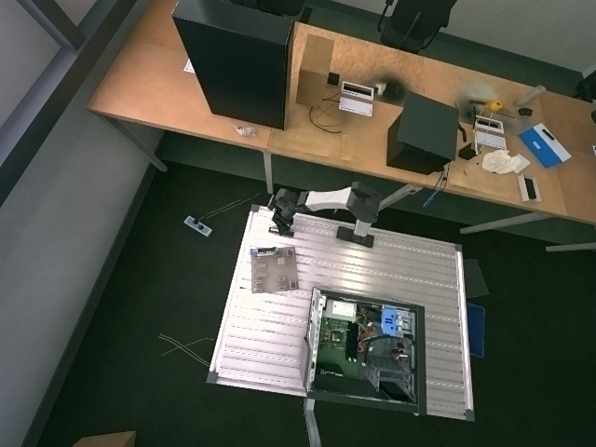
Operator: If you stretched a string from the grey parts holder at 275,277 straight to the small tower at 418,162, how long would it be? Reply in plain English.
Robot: I get 108 centimeters.
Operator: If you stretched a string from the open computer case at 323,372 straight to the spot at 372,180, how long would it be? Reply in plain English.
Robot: I get 186 centimeters.
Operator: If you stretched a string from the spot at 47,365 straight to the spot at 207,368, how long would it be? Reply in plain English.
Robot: I get 99 centimeters.
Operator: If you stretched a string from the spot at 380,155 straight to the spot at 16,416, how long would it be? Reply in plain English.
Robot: I get 277 centimeters.
